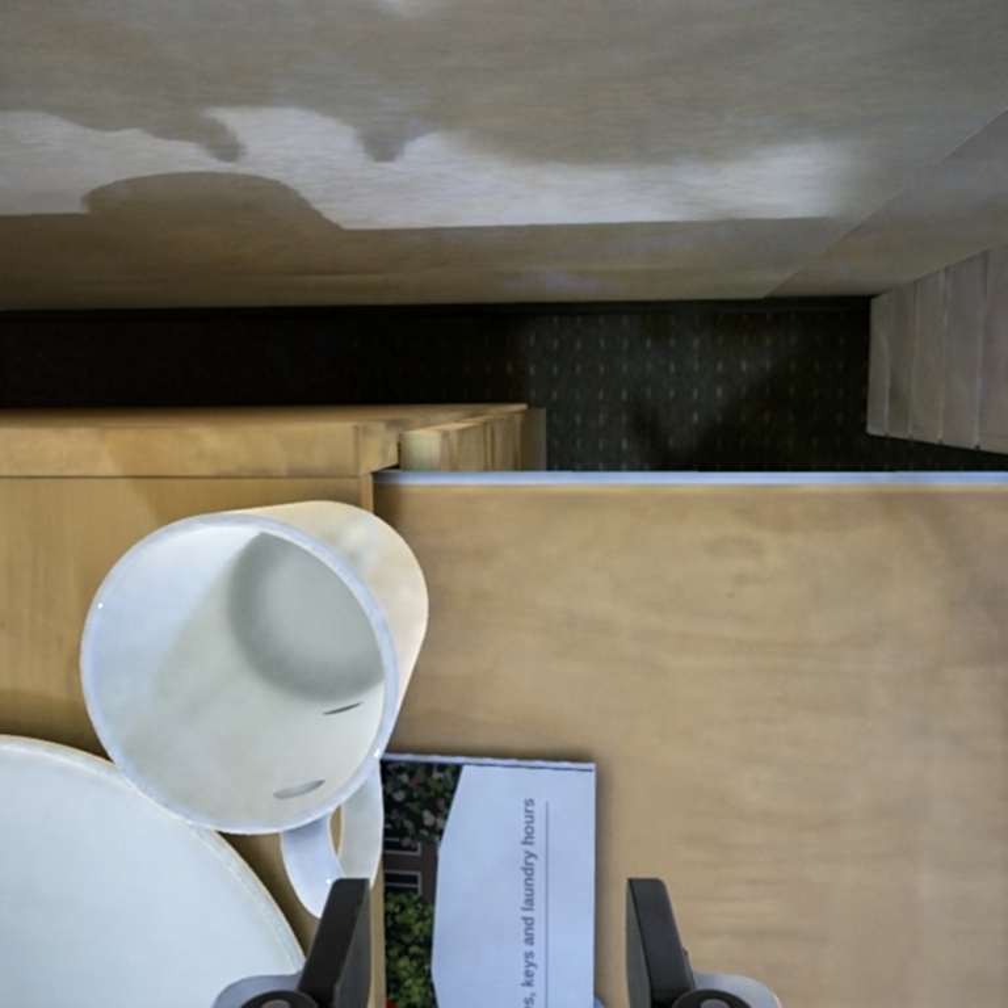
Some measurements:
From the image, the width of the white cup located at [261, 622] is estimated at 3.6 inches.
